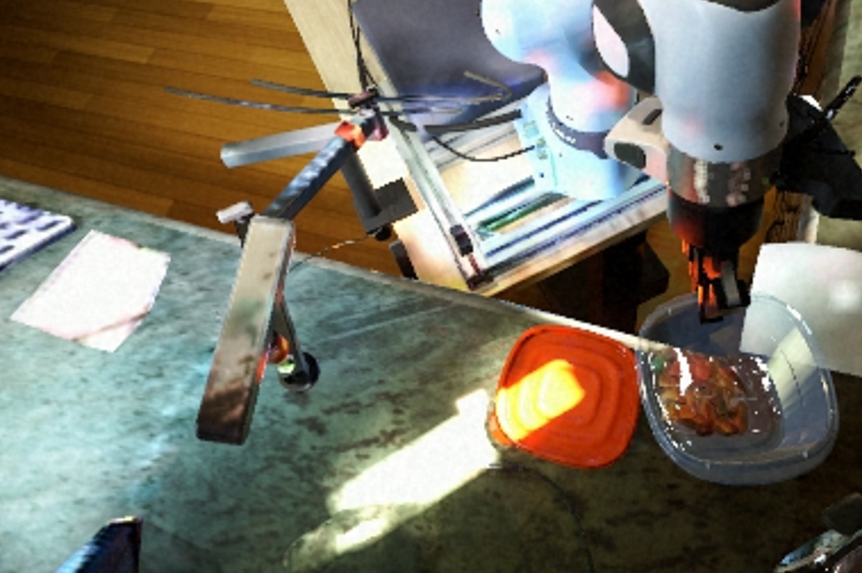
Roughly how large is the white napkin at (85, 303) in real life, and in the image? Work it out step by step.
Actual size ≈ 16.5 cm
Opposite edges: (71, 341), (110, 236)
Size in pixels = √((110 - 71)² + (341 - 236)²) = 112 px
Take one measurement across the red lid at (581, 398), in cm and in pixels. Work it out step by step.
Actual size ≈ 15.9 cm
Opposite edges: (500, 378), (638, 412)
Size in pixels = √((638 - 500)² + (412 - 378)²) = 142 px
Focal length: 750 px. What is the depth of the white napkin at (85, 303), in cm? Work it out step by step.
Depth = focal length × actual size / size in pixels = 750 × 16.5 / 112 = 110.5 cm
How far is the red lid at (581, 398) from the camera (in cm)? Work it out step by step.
Depth = focal length × actual size / size in pixels = 750 × 15.9 / 142 = 84.0 cm
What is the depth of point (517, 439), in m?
0.831
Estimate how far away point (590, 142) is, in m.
0.972
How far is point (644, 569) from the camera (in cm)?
75.2
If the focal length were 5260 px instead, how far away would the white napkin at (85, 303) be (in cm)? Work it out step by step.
Depth = focal length × actual size / size in pixels = 5260 × 16.5 / 112 = 774.9 cm
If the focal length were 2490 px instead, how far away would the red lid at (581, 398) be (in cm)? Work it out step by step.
Depth = focal length × actual size / size in pixels = 2490 × 15.9 / 142 = 278.8 cm
